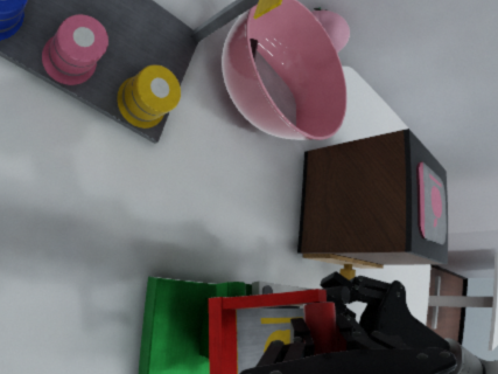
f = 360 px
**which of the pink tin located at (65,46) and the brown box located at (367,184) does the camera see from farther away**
the brown box

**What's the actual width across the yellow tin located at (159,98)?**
1.8 inches

